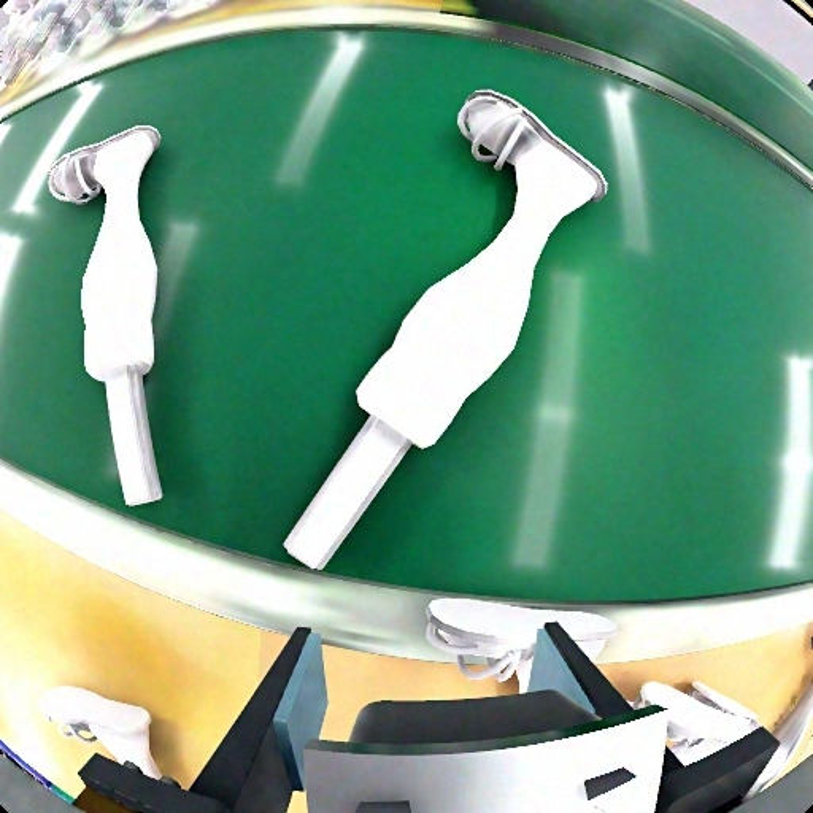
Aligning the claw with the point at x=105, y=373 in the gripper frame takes 15.1 cm left and 9.4 cm up.
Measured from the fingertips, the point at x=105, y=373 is 18.6 cm away.
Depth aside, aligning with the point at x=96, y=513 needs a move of 17.7 cm left and 2.0 cm up.
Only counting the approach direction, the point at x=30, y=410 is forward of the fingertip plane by 7.7 cm.
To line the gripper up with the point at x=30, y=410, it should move 25.4 cm left and 7.6 cm up.
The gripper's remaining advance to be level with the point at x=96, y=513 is 6.5 cm.
